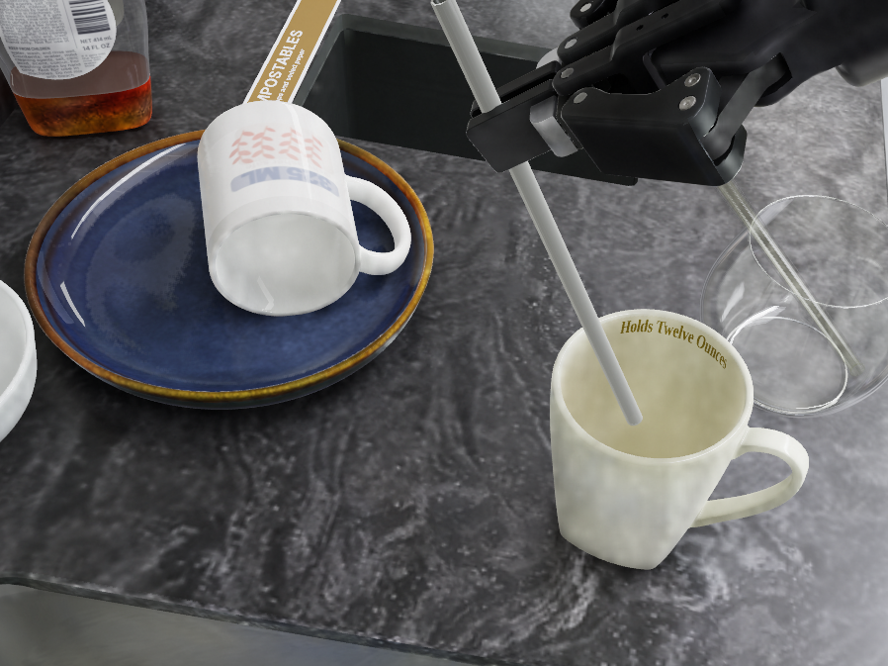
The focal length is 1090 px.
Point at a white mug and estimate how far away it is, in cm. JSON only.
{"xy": [254, 175], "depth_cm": 58.3}
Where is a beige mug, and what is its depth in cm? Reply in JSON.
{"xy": [654, 491], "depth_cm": 48.6}
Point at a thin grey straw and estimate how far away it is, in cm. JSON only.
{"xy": [526, 188], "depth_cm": 40.9}
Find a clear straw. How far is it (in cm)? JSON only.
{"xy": [728, 192], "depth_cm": 55.8}
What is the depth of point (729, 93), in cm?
32.4
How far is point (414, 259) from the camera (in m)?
0.653
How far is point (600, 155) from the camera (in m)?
0.355
